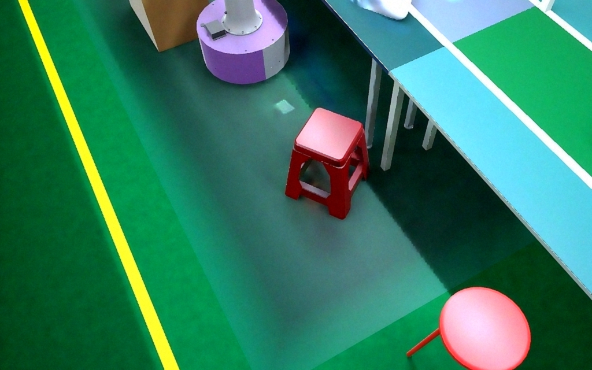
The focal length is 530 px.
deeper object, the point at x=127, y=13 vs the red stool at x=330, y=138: the point at x=127, y=13
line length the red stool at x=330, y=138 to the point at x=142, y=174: 115cm
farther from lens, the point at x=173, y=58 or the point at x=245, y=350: the point at x=173, y=58
